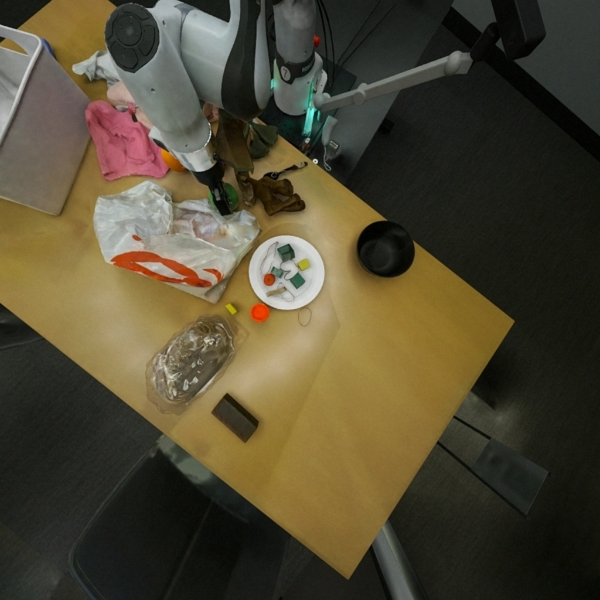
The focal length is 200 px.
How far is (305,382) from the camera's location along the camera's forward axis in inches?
23.10

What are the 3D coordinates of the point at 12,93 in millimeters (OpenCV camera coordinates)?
(-862, -619, 591)

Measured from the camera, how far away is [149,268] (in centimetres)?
45.5

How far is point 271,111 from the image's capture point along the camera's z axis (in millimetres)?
726

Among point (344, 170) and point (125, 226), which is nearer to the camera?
point (125, 226)

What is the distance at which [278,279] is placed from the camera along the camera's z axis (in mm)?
605

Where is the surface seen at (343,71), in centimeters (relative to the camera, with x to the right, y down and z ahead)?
(16.9, -88.4, 76.2)

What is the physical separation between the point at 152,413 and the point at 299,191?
0.787 meters

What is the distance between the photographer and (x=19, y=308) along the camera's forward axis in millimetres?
553

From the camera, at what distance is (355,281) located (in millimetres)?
622

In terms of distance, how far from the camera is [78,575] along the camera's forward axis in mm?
363

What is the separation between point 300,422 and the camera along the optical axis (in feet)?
1.892

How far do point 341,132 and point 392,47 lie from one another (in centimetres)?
45.0

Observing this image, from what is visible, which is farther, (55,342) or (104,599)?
(55,342)

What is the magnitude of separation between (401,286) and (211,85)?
0.634m

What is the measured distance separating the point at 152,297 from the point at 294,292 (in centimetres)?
41.6
